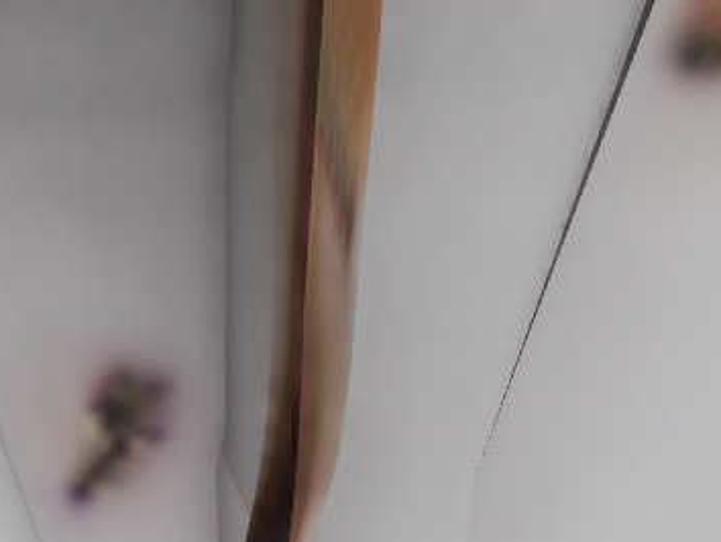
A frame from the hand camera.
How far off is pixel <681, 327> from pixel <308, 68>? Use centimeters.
About 15.2 centimeters.
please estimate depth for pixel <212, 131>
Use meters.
About 0.252 meters.
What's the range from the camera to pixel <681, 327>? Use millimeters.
About 282 millimeters.
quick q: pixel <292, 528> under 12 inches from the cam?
Yes.
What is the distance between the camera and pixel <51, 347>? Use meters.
About 0.279 meters.
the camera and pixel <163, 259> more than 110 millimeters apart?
Yes.
